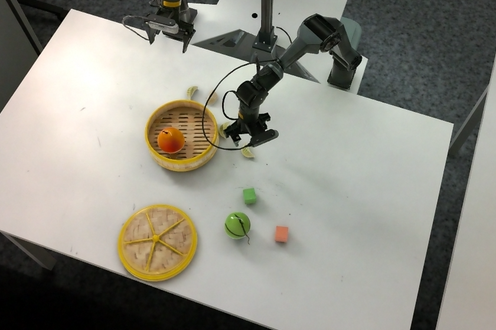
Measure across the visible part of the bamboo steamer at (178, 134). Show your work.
Real size ≈ 22.8 cm
Edges: (168, 102), (189, 170)
Size in pixels = √((189 - 168)² + (170 - 102)²) = 71 px
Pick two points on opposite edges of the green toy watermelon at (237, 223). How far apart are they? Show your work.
Real size ≈ 7.5 cm
Edges: (236, 239), (238, 212)
Size in pixels = √((238 - 236)² + (239 - 212)²) = 27 px
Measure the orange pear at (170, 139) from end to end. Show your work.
Real size ≈ 7.6 cm
Edges: (161, 149), (180, 131)
Size in pixels = √((180 - 161)² + (149 - 131)²) = 26 px
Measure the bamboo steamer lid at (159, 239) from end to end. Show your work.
Real size ≈ 22.1 cm
Edges: (128, 271), (186, 213)
Size in pixels = √((186 - 128)² + (271 - 213)²) = 82 px
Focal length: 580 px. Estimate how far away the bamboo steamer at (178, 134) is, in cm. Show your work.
Distance from the camera = focal length × real size / size in pixels = 580 × 22.8 / 71 = 186.3 cm
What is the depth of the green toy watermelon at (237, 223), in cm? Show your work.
Distance from the camera = focal length × real size / size in pixels = 580 × 7.5 / 27 = 161.1 cm
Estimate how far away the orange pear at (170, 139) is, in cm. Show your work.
Distance from the camera = focal length × real size / size in pixels = 580 × 7.6 / 26 = 169.5 cm
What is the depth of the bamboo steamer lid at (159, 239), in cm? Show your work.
Distance from the camera = focal length × real size / size in pixels = 580 × 22.1 / 82 = 156.3 cm
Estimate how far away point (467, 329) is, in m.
1.572
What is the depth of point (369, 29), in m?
3.016
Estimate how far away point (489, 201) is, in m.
1.760
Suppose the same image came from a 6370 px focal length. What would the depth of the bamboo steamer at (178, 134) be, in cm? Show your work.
Distance from the camera = focal length × real size / size in pixels = 6370 × 22.8 / 71 = 2045.6 cm
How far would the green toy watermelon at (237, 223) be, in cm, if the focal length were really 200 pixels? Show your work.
Distance from the camera = focal length × real size / size in pixels = 200 × 7.5 / 27 = 55.6 cm
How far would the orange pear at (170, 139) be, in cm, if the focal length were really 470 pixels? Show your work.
Distance from the camera = focal length × real size / size in pixels = 470 × 7.6 / 26 = 137.4 cm
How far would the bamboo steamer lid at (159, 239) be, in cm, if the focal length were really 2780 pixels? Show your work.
Distance from the camera = focal length × real size / size in pixels = 2780 × 22.1 / 82 = 749.2 cm
